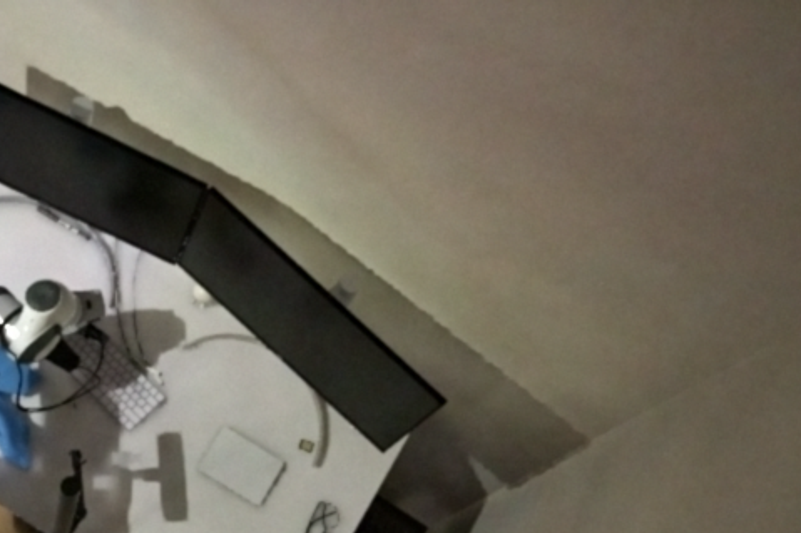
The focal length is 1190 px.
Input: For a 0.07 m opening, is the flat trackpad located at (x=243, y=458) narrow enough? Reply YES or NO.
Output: NO.
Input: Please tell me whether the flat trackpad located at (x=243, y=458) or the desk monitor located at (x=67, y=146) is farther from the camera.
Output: The flat trackpad is farther.
